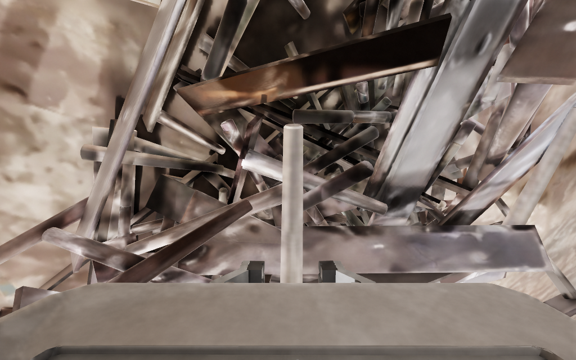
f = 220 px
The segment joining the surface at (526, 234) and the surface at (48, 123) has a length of 55.2 cm.
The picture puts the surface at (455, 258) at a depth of 21.1 cm.
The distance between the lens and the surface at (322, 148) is 25.5 cm.
